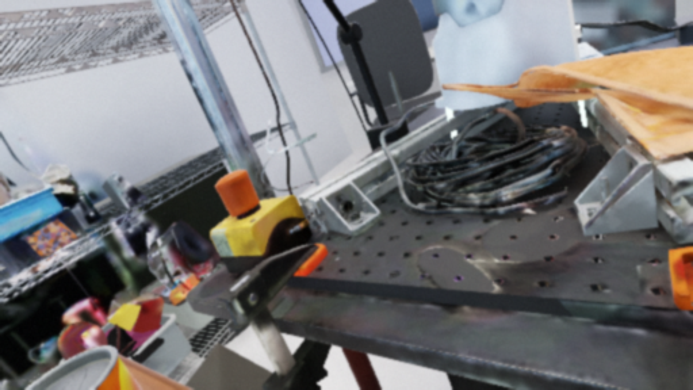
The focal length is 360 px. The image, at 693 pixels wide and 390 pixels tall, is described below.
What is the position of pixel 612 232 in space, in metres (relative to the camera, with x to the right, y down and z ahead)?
(0.168, 0.024, 0.228)

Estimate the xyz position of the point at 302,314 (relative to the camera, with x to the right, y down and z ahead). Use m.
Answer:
(-0.035, 0.096, 0.287)

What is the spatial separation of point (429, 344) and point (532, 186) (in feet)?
0.50

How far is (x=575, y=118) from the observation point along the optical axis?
44.1cm

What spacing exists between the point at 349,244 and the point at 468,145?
17.9 centimetres

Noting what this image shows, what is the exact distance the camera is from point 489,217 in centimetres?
29.9

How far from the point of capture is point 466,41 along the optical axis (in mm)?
380

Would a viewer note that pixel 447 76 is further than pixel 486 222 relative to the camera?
Yes

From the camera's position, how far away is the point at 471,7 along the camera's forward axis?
0.36m

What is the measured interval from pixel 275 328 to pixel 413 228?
147 millimetres

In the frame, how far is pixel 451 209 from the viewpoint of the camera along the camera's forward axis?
1.062ft

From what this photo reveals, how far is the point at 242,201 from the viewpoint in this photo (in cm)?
37.7

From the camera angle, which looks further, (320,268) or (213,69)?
(213,69)

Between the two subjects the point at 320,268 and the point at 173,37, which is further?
the point at 173,37

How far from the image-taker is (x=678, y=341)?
0.16m

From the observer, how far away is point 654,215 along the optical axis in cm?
21.6

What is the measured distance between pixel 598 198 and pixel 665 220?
0.05 metres
